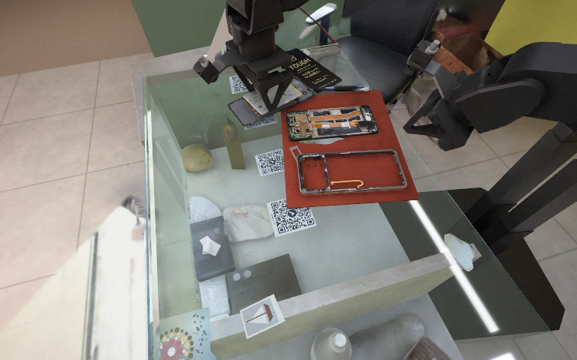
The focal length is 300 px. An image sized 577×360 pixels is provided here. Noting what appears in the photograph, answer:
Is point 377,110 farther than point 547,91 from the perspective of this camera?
Yes

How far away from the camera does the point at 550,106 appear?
1.035 ft

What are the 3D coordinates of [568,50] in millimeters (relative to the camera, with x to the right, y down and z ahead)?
(288, -134, 307)

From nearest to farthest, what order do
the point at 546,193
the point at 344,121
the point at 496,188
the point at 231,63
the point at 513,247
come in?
the point at 231,63, the point at 344,121, the point at 546,193, the point at 496,188, the point at 513,247

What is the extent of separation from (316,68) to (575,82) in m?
0.45

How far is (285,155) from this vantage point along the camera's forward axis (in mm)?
508

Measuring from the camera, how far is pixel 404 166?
1.613 ft

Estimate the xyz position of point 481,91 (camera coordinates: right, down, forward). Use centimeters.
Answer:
(22.0, -10.2, 34.0)

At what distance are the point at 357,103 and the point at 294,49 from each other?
0.22 meters

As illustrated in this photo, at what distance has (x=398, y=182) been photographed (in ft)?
1.55

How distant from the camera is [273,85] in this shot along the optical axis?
467 mm

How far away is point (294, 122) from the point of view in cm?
54.7

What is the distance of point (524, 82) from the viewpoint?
308mm

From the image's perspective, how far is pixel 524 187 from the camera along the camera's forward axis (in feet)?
2.83

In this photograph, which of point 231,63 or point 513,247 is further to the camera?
point 513,247

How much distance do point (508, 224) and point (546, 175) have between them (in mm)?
169

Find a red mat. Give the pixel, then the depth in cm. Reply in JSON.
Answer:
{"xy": [341, 100], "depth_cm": 58.9}

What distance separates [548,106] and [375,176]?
0.23 m
